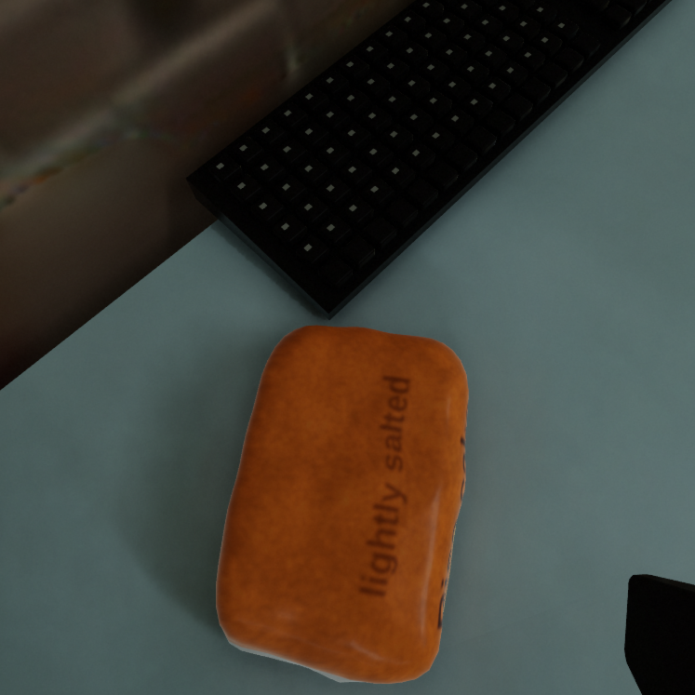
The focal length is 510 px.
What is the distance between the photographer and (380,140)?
32.9 centimetres

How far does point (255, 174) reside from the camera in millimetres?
315

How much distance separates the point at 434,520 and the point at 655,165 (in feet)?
0.95

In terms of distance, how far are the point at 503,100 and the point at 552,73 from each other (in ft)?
0.12

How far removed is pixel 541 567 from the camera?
0.26m

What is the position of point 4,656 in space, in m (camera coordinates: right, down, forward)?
(-0.167, 0.150, 0.246)

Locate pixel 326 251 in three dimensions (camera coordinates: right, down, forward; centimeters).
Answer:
(-1.3, -5.6, 29.8)

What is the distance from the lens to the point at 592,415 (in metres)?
0.28

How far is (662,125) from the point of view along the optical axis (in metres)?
0.35

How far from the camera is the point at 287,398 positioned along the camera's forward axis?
0.709ft

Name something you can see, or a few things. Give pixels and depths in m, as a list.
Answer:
- black keyboard (334,214): 0.312 m
- orange packet (335,439): 0.210 m

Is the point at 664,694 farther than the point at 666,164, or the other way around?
the point at 666,164

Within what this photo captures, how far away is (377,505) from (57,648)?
182mm

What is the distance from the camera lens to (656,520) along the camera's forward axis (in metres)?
0.26

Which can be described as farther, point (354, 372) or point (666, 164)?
point (666, 164)

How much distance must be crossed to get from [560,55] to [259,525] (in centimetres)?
35.8

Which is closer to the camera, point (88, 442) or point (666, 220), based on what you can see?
point (88, 442)

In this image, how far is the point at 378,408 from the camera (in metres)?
0.21
